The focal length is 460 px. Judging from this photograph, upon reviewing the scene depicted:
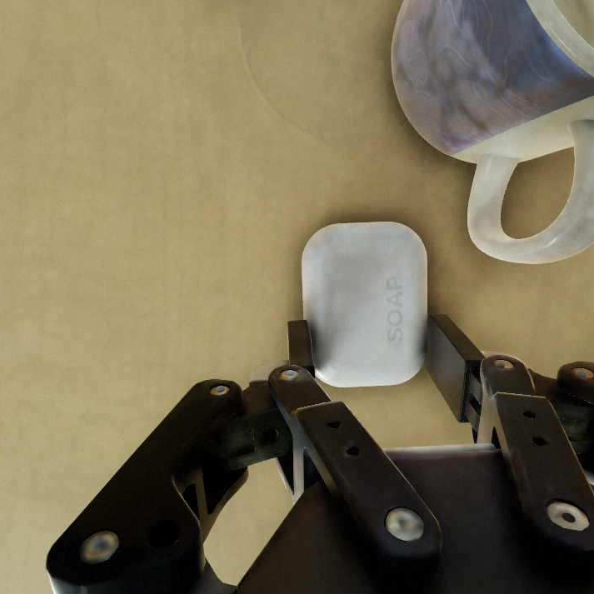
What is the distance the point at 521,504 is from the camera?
76mm

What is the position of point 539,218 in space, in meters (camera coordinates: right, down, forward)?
(0.093, -0.030, 0.176)

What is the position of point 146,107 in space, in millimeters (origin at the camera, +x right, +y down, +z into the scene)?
(-55, -69, 166)

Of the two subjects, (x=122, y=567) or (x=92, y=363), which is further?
(x=92, y=363)

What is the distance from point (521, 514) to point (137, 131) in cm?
16.3

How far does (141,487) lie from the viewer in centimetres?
8.5

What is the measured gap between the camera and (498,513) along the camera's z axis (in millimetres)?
80

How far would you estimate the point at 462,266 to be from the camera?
177 mm

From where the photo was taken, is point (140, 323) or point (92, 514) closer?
point (92, 514)

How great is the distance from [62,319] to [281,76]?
0.122 m

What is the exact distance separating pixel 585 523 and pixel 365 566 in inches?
1.35

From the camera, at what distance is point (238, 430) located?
11.5cm

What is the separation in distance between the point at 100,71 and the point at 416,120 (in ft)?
0.371

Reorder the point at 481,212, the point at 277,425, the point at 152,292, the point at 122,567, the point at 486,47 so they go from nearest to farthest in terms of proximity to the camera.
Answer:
the point at 122,567, the point at 486,47, the point at 277,425, the point at 481,212, the point at 152,292

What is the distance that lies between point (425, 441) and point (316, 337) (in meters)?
0.069

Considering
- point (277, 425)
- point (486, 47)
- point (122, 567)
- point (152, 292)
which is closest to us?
point (122, 567)

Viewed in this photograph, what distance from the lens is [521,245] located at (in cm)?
12.1

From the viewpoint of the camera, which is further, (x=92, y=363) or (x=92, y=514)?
(x=92, y=363)

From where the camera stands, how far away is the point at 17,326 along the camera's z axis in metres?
0.175

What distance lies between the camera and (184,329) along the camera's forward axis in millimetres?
177

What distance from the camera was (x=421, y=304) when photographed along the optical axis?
0.159 meters

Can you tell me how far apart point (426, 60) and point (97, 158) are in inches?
4.62

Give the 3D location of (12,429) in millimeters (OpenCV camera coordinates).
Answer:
(-112, 52, 181)
